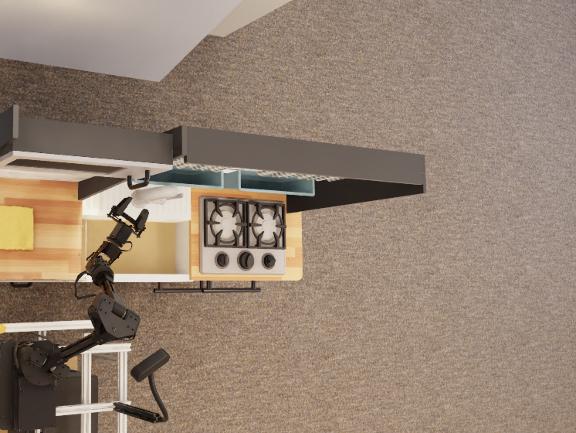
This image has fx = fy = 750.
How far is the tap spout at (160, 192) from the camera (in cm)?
173.9
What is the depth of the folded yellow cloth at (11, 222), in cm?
177.9
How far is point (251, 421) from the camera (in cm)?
270.1
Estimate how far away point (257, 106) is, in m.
2.849
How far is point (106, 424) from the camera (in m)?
2.418
